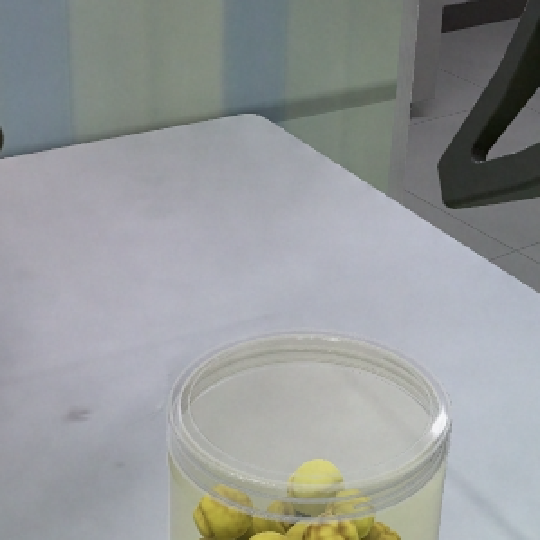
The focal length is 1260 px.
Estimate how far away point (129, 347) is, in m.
0.680
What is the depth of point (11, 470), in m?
0.579
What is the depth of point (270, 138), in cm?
95.7
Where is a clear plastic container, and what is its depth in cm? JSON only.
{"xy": [363, 400], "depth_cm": 44.2}
